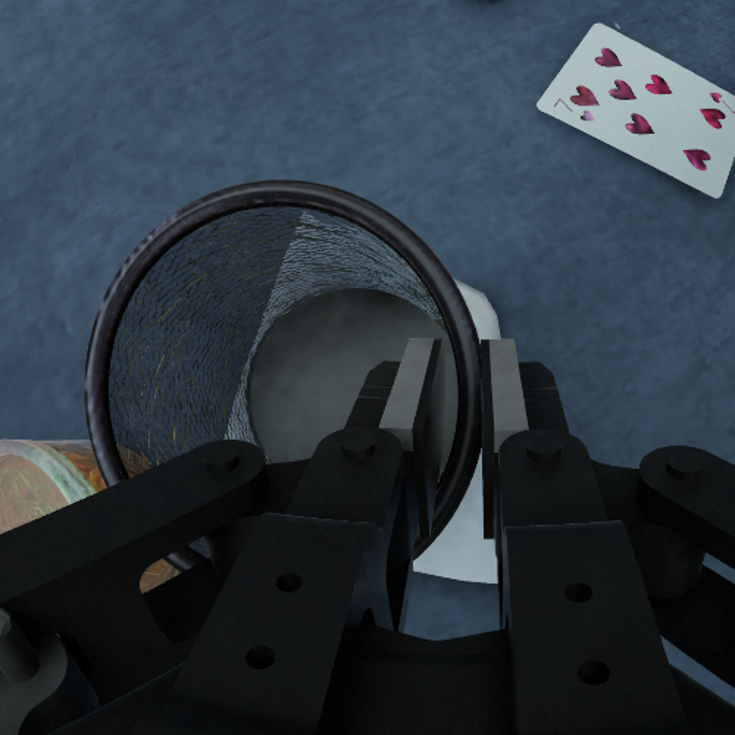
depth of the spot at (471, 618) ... 21.7 centimeters.
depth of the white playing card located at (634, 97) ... 21.4 centimeters.
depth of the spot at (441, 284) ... 11.0 centimeters.
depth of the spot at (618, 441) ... 21.0 centimeters.
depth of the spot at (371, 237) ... 12.4 centimeters.
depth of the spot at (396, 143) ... 23.5 centimeters.
